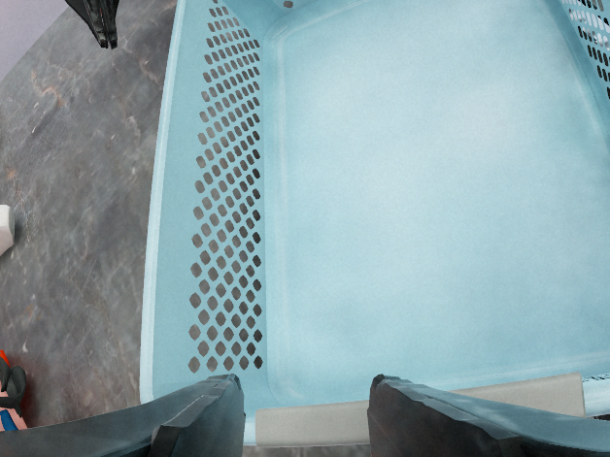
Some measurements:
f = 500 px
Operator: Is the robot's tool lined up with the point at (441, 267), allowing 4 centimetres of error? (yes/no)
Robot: No
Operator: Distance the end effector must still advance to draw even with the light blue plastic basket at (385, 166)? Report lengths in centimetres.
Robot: 17.7 centimetres
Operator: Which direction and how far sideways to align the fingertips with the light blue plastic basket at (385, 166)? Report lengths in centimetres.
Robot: Right: 4.9 centimetres
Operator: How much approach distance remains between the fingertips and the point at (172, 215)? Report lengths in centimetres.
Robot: 12.6 centimetres
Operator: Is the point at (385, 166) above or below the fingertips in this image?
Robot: Above
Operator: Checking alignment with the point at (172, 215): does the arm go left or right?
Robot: Left
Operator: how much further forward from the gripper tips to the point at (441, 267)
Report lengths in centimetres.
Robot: 12.0 centimetres
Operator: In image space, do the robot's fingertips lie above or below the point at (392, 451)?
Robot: Above
